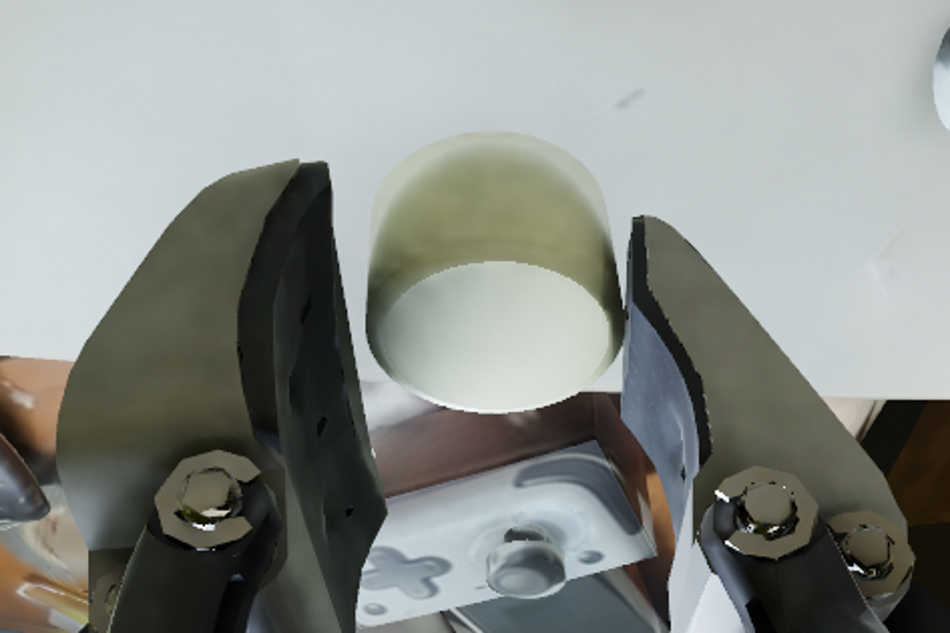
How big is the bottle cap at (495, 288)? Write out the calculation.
Real size ≈ 3.5 cm
Endpoints: (495, 131), (495, 411)
Size in pixels = 411 - 131 = 280 px
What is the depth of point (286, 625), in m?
0.085
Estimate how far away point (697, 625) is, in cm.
8.9
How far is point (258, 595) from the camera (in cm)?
7.9
